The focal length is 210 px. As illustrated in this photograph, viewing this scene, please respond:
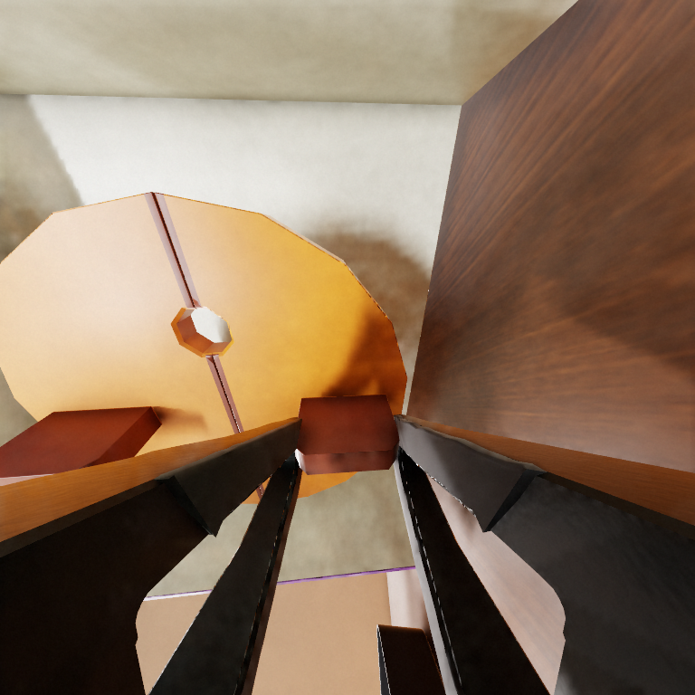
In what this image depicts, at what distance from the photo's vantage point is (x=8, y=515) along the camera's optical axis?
1.5cm

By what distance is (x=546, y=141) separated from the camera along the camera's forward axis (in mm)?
70

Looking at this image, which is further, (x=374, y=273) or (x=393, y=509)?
(x=393, y=509)

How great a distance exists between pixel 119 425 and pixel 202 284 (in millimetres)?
58

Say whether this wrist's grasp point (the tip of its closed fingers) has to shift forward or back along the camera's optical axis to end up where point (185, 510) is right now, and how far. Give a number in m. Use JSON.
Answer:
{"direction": "back", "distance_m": 0.056}

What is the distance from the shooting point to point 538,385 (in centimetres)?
7.6

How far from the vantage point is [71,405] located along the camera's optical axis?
7.7cm

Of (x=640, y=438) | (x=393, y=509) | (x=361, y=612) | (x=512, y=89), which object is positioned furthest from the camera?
(x=361, y=612)

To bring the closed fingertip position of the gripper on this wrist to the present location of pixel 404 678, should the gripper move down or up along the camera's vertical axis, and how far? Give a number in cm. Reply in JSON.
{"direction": "down", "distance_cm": 22.5}

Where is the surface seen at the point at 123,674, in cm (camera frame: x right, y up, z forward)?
(-1.9, -2.8, 1.8)

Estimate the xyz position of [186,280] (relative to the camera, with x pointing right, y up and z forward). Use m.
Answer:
(-0.046, 0.019, 0.060)

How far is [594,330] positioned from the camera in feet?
0.20

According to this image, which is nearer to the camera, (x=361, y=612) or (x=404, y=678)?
(x=404, y=678)

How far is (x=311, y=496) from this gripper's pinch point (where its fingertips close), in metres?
0.11

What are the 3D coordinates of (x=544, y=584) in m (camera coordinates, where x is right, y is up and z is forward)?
(0.072, -0.087, 0.078)

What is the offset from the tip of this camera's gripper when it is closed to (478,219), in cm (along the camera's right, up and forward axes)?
(6.3, 9.4, 2.4)

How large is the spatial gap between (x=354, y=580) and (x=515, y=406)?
0.47 m

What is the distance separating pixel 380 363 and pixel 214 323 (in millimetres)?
109

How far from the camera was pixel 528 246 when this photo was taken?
0.256 ft

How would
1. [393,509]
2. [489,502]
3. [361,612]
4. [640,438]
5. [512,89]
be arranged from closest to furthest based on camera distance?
[489,502] → [640,438] → [512,89] → [393,509] → [361,612]

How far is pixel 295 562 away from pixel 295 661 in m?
0.42

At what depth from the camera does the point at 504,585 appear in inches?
3.84

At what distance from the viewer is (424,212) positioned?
10.9cm

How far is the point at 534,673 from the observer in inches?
1.38

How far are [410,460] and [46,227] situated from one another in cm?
11.5

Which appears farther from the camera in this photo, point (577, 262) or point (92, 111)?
point (92, 111)

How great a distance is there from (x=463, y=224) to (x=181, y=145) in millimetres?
137
